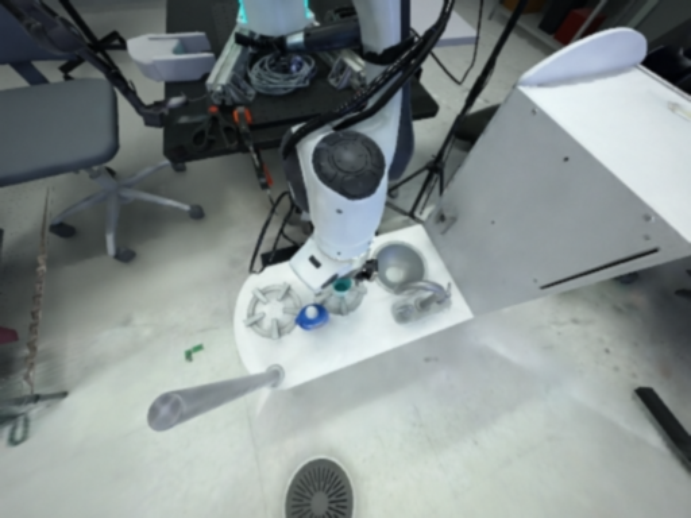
the blue detergent bottle at 321,314 depth value - 17.8 inches
estimated depth of the faucet at 423,285 - 16.4 inches
the blue detergent bottle at 321,314 to the enabling switch at 336,37 straight line - 23.2 inches
Euclidean the scissors at 226,126–the coiled grey cable at 262,88 - 5.1 inches
est. distance the flat panel at 607,46 to the office chair at 78,130 - 53.2 inches
the scissors at 226,126 distance from lens - 17.0 inches
range delta the enabling switch at 336,37 minus the flat panel at 607,46 - 5.7 inches
farther item, the coiled grey cable at 262,88 vs the office chair at 78,130 - The office chair
